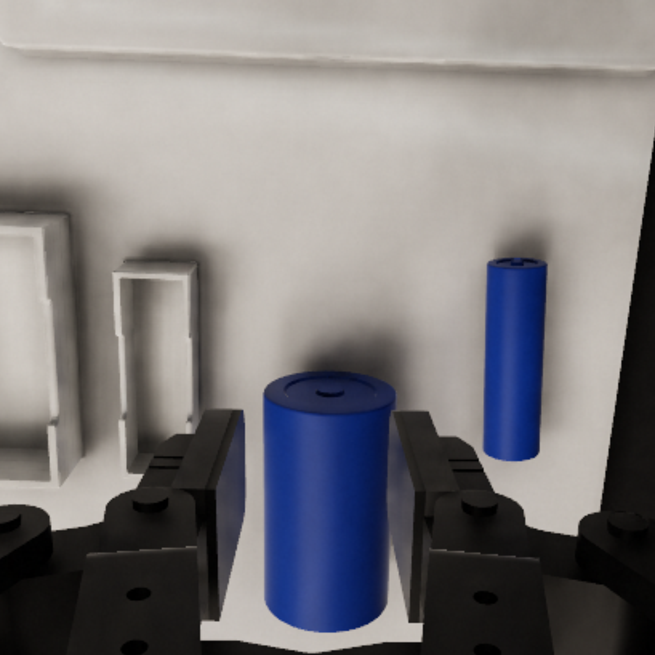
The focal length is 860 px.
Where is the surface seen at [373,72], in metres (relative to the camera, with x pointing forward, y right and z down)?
(0.206, 0.011, -0.060)

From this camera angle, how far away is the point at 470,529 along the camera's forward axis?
0.110m

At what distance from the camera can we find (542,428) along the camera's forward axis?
0.229 m

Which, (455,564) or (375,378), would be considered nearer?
(455,564)

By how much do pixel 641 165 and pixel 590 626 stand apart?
0.135 m

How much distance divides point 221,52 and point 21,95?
0.173 feet

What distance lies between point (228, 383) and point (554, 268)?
8.9cm

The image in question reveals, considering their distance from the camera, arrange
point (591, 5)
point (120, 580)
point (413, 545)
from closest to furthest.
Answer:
1. point (120, 580)
2. point (413, 545)
3. point (591, 5)

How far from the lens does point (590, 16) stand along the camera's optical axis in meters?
0.190

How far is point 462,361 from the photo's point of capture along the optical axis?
8.82 inches

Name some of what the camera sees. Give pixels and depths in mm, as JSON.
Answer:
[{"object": "thin blue cylinder", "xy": [503, 293], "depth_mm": 206}, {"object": "thick blue cylinder", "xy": [305, 558], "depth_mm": 204}]

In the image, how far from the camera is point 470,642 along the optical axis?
0.256 ft

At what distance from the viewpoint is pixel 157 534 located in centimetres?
10.7

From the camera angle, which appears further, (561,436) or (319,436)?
(561,436)

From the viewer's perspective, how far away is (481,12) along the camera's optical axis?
19.0cm

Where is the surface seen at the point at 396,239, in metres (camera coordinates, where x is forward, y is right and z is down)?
(0.216, 0.017, -0.022)

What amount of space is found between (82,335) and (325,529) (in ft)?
0.267

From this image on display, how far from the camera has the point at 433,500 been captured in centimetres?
12.3
